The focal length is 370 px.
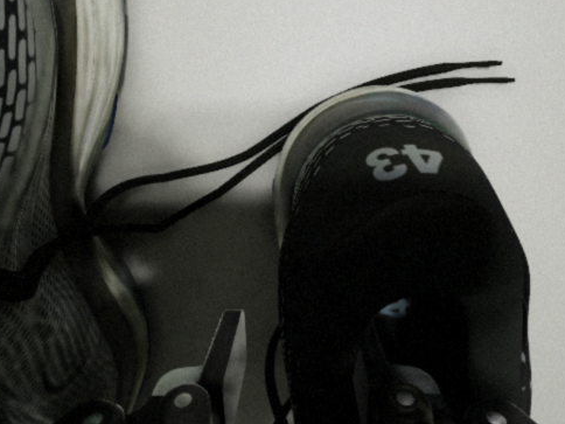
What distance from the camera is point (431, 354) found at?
0.550ft

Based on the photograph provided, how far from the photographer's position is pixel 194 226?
0.18 meters

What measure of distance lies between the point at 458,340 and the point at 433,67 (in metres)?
0.12

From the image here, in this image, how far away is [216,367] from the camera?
0.10 m

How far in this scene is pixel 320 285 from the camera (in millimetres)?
77

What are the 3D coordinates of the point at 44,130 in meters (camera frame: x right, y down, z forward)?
(-0.075, -0.026, 0.122)

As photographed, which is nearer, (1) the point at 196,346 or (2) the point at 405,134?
(2) the point at 405,134

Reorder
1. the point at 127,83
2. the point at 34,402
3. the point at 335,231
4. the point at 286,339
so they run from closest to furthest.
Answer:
the point at 335,231 < the point at 286,339 < the point at 34,402 < the point at 127,83

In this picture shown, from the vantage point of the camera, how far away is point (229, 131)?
0.17 metres

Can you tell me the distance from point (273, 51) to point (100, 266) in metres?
0.12

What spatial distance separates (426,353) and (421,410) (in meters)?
0.09

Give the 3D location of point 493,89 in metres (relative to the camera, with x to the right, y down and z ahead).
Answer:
(0.090, -0.053, 0.155)

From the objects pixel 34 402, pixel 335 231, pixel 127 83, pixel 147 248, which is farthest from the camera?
pixel 147 248

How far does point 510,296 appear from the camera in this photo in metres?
0.08

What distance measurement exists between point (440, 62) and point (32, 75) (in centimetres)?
14.8

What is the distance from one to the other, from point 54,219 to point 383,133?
0.13m

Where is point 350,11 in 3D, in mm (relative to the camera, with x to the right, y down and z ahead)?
(28, -82, 151)

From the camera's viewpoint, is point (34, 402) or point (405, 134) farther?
point (34, 402)

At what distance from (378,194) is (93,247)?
142 millimetres

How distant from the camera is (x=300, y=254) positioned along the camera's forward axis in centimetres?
9.0

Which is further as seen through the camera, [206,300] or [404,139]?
[206,300]

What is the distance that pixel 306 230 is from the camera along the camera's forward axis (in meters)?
0.09

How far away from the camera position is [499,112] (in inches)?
6.19
